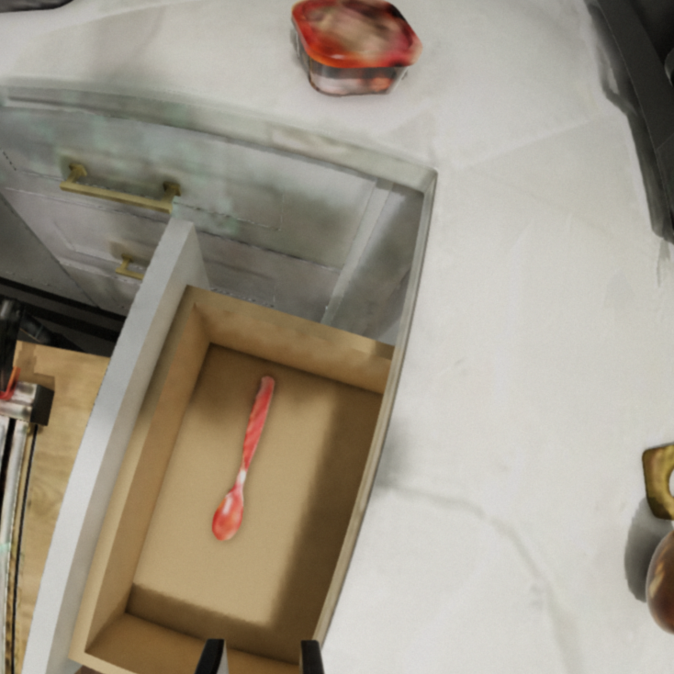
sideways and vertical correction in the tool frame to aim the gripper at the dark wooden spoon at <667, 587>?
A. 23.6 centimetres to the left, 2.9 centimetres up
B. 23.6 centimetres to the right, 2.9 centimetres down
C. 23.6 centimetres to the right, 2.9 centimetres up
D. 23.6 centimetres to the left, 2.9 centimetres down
B. 23.6 centimetres to the right, 2.9 centimetres down
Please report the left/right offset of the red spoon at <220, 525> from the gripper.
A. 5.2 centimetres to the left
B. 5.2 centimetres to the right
A. 5.2 centimetres to the left
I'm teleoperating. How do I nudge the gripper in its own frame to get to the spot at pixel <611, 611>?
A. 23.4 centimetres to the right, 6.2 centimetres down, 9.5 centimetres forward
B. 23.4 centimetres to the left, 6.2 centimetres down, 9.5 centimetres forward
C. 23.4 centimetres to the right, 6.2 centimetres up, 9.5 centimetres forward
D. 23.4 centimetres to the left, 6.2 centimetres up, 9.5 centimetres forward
A. 23.4 centimetres to the right, 6.2 centimetres down, 9.5 centimetres forward
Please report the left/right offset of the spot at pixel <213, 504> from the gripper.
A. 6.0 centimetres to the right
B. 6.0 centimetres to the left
B. 6.0 centimetres to the left
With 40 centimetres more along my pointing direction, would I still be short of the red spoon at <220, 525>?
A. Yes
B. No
B. No
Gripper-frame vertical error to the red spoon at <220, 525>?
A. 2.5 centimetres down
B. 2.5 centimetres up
A. 2.5 centimetres down
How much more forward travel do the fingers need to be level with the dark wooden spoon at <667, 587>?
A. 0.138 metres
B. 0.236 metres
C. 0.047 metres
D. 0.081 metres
C. 0.047 metres
